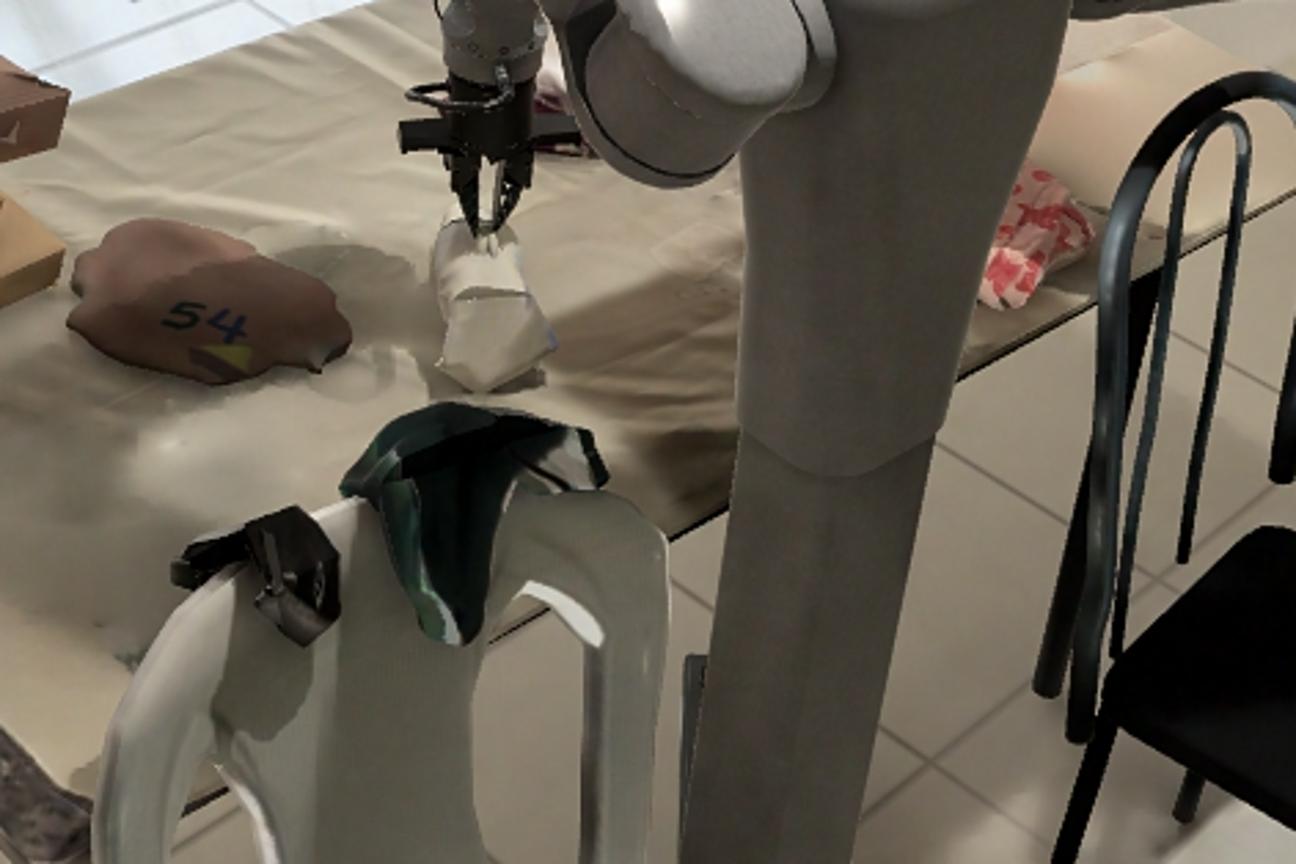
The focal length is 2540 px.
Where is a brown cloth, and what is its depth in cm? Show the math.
Pixel: (127, 284)
Endpoints: (73, 272), (350, 343)
Size in pixels = sqrt((350 - 73)^2 + (343 - 272)^2) = 286 px
Actual size ≈ 24.2 cm
Depth = focal length * actual size / size in pixels = 2540 * 24.2 / 286 = 214.9 cm
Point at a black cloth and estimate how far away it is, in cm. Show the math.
Pixel: (293, 554)
Endpoints: (209, 532), (340, 596)
Size in pixels = sqrt((340 - 209)^2 + (596 - 532)^2) = 146 px
Actual size ≈ 9.5 cm
Depth = focal length * actual size / size in pixels = 2540 * 9.5 / 146 = 165.3 cm
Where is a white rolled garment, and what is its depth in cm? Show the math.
Pixel: (491, 323)
Endpoints: (438, 298), (536, 298)
Size in pixels = 536 - 438 = 98 px
Actual size ≈ 7.8 cm
Depth = focal length * actual size / size in pixels = 2540 * 7.8 / 98 = 202.2 cm
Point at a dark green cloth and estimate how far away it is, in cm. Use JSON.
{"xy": [449, 466], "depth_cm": 164.8}
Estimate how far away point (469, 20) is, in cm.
191.3
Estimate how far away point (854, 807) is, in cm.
208.3
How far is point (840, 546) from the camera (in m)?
1.85
